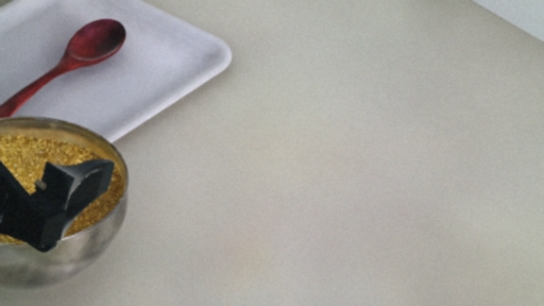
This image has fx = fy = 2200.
### Camera distance of the reddish-brown wooden spoon @ (100, 40)?
About 1.79 m

### What's the camera depth reading for the golden granules @ (15, 166)?
About 1.57 m

### What depth does the camera see the spot at (368, 77) at?
About 1.79 m

### Camera-to-spot at (69, 281) range?
About 1.57 m

